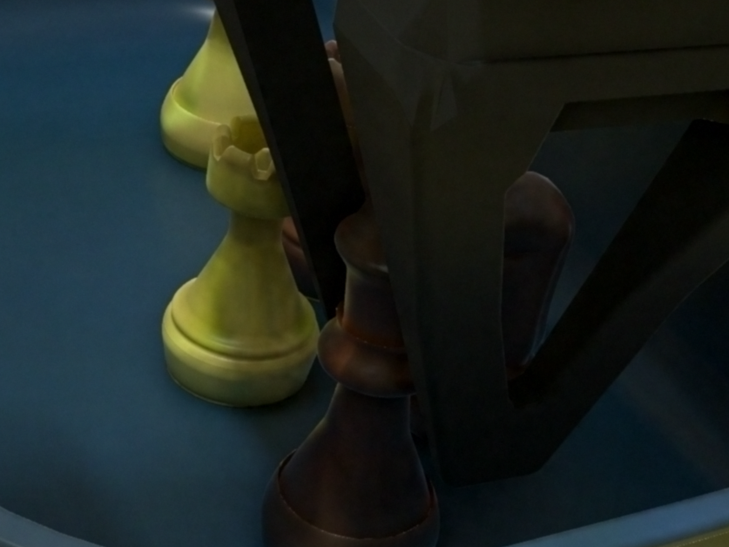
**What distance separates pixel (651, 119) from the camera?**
20.8 centimeters

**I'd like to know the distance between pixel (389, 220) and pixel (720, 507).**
4.8 centimeters

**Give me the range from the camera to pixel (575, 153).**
33.9 centimeters

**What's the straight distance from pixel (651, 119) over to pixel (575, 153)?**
13.1 centimeters

